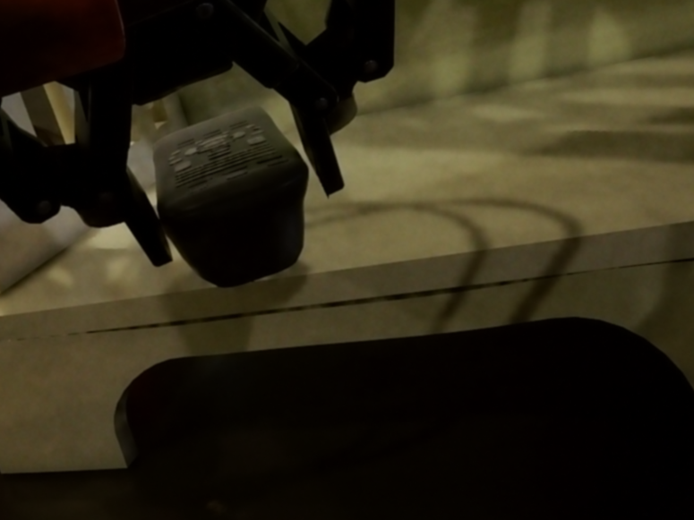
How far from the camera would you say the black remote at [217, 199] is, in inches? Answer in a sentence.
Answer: The distance from the camera to the black remote at [217, 199] is 11.3 in.
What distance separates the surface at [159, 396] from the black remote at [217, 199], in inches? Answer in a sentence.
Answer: A string stretched from the surface at [159, 396] to the black remote at [217, 199] would measure 10.2 in.
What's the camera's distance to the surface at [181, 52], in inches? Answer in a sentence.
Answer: Seen from the camera, the surface at [181, 52] lies at a depth of 10.4 in.
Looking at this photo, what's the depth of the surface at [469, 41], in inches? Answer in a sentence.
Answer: The camera's distance to the surface at [469, 41] comes out to 22.6 in.
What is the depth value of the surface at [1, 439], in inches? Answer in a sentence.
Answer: From the lens, the surface at [1, 439] is about 18.5 in away.
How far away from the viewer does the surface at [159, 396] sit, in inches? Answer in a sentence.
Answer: The photo places the surface at [159, 396] at a depth of 20.4 in.
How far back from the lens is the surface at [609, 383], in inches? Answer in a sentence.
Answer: From the viewpoint of this photo, the surface at [609, 383] is 16.1 in away.
